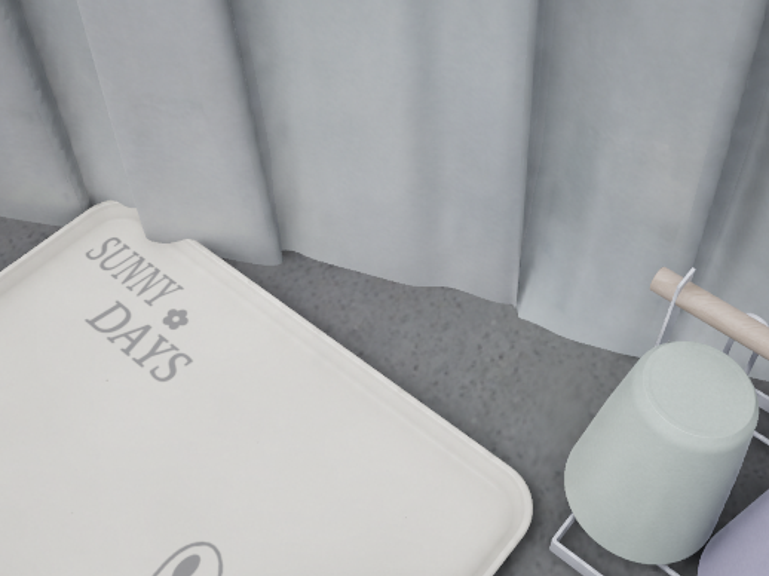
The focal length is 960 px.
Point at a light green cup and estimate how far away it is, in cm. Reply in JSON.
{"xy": [659, 505], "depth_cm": 45.9}
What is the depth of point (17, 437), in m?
0.58
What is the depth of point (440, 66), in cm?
51.7
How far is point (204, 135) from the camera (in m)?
0.57
